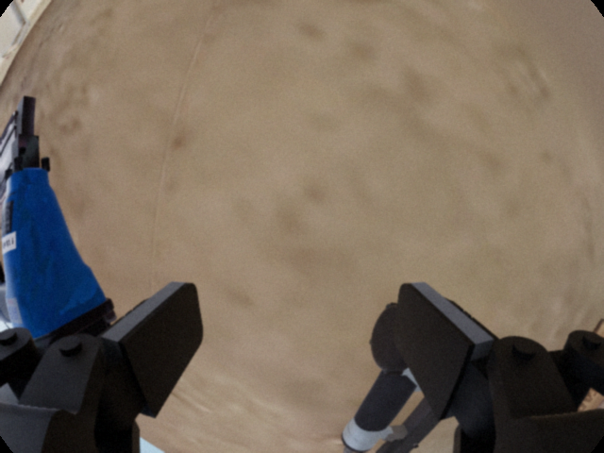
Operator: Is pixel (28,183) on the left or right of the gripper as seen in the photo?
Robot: left
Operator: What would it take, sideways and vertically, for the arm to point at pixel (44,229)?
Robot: left: 0.191 meters, up: 0.017 meters
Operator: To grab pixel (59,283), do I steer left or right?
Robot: left
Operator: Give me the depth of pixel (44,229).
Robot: ~0.119 meters
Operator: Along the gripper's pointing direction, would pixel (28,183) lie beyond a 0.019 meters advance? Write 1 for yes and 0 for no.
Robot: 1
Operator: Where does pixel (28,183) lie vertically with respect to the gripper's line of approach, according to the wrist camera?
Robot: up: 0.054 meters
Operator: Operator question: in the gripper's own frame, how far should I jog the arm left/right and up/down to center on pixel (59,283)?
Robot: left: 0.176 meters, down: 0.022 meters
